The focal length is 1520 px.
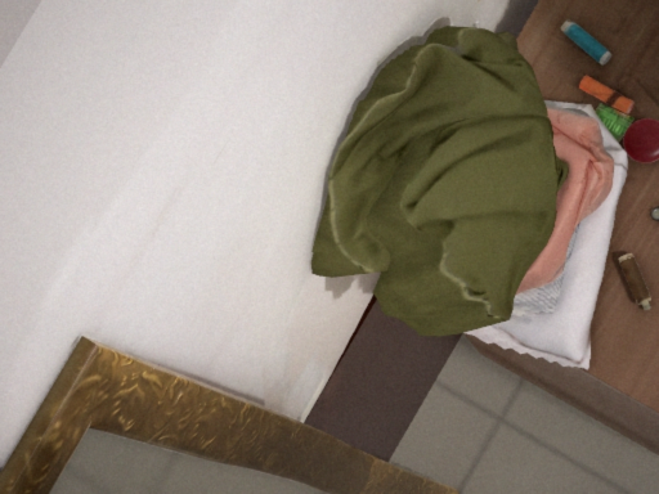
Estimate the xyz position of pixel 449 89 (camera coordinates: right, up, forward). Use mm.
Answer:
(109, 143, 1374)

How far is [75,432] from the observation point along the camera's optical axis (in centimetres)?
109.7

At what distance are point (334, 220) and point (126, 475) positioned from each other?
12.72 inches

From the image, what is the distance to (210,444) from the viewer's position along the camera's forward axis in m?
1.346

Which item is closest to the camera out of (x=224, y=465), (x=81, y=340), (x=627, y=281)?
(x=81, y=340)

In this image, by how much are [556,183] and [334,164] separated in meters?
0.206

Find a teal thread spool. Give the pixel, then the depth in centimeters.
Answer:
[591, 48], 158.8 centimeters

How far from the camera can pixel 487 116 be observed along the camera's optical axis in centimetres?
137.3

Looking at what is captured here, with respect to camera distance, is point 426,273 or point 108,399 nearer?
point 108,399

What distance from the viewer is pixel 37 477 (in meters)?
1.078

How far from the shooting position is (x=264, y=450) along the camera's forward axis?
147.9 cm

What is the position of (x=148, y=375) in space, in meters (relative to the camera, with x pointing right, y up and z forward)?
(-0.139, -0.098, 1.165)

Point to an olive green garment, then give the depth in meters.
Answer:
(438, 167), 1.378 meters

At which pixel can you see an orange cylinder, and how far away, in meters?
(595, 90), 1.579 meters

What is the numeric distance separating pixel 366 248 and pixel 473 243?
110 millimetres

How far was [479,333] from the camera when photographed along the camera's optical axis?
1.552 m

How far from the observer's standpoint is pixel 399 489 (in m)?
2.034

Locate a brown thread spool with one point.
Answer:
[633,277]

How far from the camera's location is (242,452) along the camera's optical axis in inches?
56.25

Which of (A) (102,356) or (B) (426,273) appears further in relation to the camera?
(B) (426,273)

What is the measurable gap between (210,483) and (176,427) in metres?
0.174
